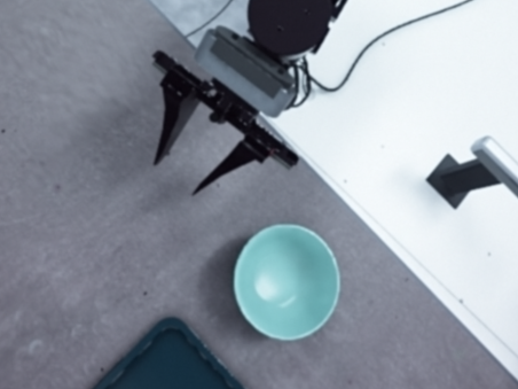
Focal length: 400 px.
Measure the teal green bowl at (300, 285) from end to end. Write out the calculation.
Physical size ≈ 12.0 cm
Opposite edges: (286, 225), (286, 339)
Size in pixels = 339 − 225 = 114 px
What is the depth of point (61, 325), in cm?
43.5
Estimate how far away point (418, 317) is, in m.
0.52
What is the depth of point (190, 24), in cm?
142.0
